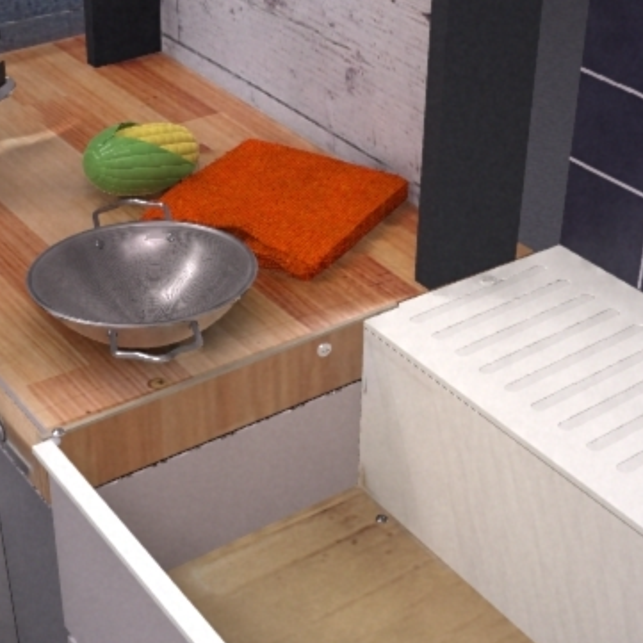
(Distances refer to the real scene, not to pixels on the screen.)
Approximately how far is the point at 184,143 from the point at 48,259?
139 mm

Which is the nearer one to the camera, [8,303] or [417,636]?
[417,636]

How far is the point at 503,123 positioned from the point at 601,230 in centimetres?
7.9

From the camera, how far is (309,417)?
2.071 feet

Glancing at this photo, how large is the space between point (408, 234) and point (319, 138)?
116mm

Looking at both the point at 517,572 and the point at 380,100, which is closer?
the point at 517,572

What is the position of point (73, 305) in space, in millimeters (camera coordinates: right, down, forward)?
(-111, -7, 608)

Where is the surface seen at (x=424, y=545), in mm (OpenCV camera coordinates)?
(48, 105, 637)

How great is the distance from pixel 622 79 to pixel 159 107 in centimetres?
31.8

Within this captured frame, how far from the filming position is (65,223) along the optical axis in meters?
0.70

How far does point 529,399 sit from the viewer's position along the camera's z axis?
1.878ft

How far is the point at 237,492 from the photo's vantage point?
2.048 ft

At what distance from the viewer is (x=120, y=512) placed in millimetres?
584

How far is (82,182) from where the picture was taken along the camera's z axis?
0.74 m

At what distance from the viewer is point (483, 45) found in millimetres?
596

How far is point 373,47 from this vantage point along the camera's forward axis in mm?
714

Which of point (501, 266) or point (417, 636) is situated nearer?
point (417, 636)
